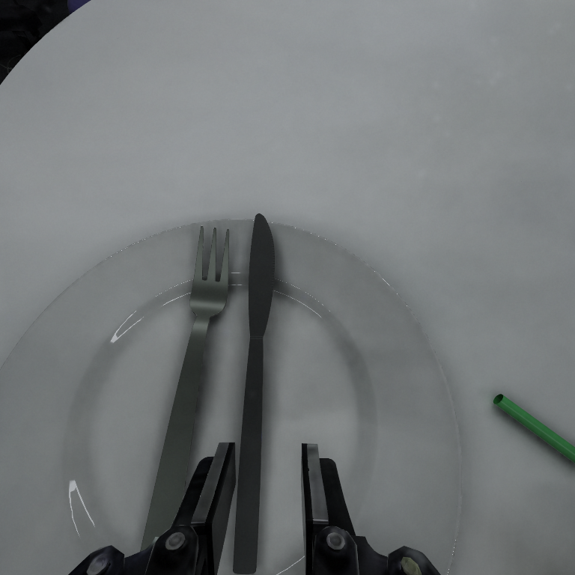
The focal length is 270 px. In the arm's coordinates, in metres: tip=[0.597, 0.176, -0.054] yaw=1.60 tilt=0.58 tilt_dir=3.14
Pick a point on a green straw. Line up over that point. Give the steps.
Green straw: at (540, 432)
Where the gripper would land: (271, 452)
Gap right in the image ≈ 0.163 m
Gap up in the image ≈ 0.009 m
Image right, in the arm's axes = (cos(yaw), sin(yaw)) = (cos(1.60), sin(1.60)) = (-0.029, 1.000)
Image up, in the arm's axes = (-sin(yaw), cos(yaw)) = (-1.000, -0.029)
Move = gap right × image right + gap up × image up = 0.163 × (-0.029, 1.000) + 0.009 × (-1.000, -0.029) = (-0.014, 0.163) m
New position = tip + move = (0.597, 0.176) + (-0.014, 0.163) = (0.583, 0.339) m
Distance to move = √((-0.014)² + 0.163²) = 0.164 m
Lined up already (within 0.02 m)? 0.164 ≥ 0.02, so no
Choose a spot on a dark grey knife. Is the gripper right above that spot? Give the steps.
Dark grey knife: at (242, 530)
Where the gripper would land: (271, 452)
Gap right in the image ≈ -0.013 m
Gap up in the image ≈ -0.034 m
Image right, in the arm's axes = (cos(yaw), sin(yaw)) = (cos(1.60), sin(1.60)) = (-0.029, 1.000)
Image up, in the arm's axes = (-sin(yaw), cos(yaw)) = (-1.000, -0.029)
Move = gap right × image right + gap up × image up = -0.013 × (-0.029, 1.000) + (-0.034) × (-1.000, -0.029) = (0.034, -0.012) m
New position = tip + move = (0.597, 0.176) + (0.034, -0.012) = (0.631, 0.164) m
Distance to move = √(0.034² + (-0.012)²) = 0.036 m
Lined up (within 0.02 m)? 0.036 ≥ 0.02, so no
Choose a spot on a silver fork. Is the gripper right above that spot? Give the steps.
Silver fork: at (206, 293)
Where the gripper would land: (271, 452)
Gap right in the image ≈ -0.048 m
Gap up in the image ≈ 0.096 m
Image right, in the arm's axes = (cos(yaw), sin(yaw)) = (cos(1.60), sin(1.60)) = (-0.029, 1.000)
Image up, in the arm's axes = (-sin(yaw), cos(yaw)) = (-1.000, -0.029)
Move = gap right × image right + gap up × image up = -0.048 × (-0.029, 1.000) + 0.096 × (-1.000, -0.029) = (-0.095, -0.051) m
New position = tip + move = (0.597, 0.176) + (-0.095, -0.051) = (0.502, 0.125) m
Distance to move = √((-0.095)² + (-0.051)²) = 0.108 m
Lined up (within 0.02 m)? 0.108 ≥ 0.02, so no
